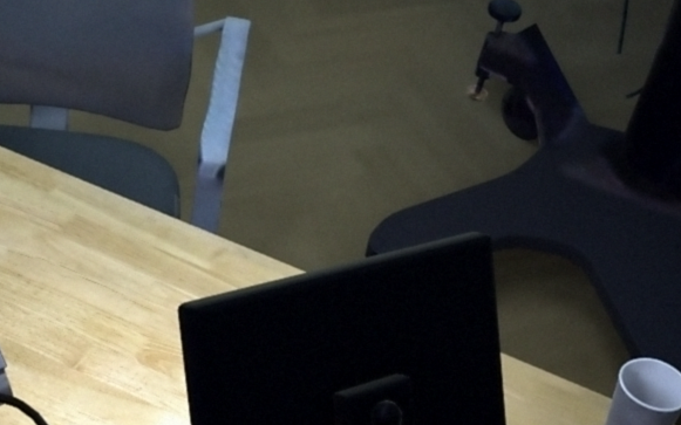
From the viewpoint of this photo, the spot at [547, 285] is 3.12 m away.
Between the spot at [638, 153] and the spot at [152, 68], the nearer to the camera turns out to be the spot at [152, 68].
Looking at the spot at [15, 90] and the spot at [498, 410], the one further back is the spot at [15, 90].
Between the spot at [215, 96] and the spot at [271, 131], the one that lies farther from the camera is the spot at [271, 131].
